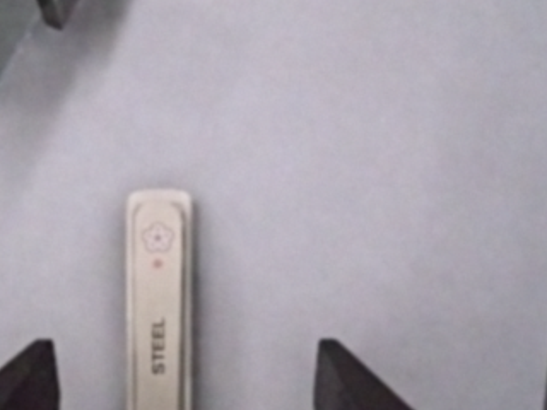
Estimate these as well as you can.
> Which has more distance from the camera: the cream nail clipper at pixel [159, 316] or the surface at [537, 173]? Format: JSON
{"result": "surface at [537, 173]"}
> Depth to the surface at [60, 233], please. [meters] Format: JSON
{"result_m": 0.150}
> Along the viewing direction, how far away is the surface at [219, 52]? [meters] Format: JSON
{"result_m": 0.169}
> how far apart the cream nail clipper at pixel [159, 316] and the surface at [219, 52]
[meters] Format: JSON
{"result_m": 0.071}
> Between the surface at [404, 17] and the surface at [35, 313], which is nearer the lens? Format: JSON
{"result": "surface at [35, 313]"}
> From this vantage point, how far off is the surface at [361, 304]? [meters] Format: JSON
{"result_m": 0.154}
